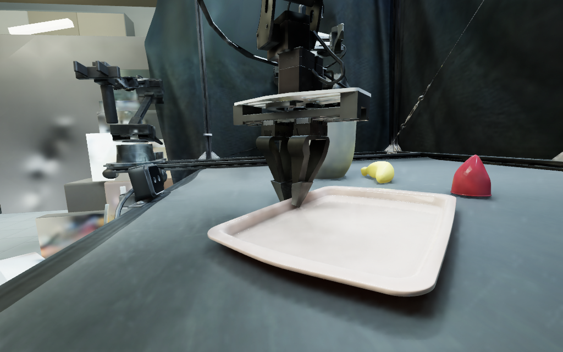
* **the spot at pixel (296, 49) z distance from camera (centimeters):** 25
* **the red rounded toy seen at (474, 183) z distance from camera (centimeters):** 30
* **the yellow banana seen at (387, 173) z distance from camera (centimeters):** 42
* **the pale pink tray seen at (340, 238) z distance from camera (centimeters):** 19
* **the spot at pixel (394, 12) z distance from camera (centimeters):** 97
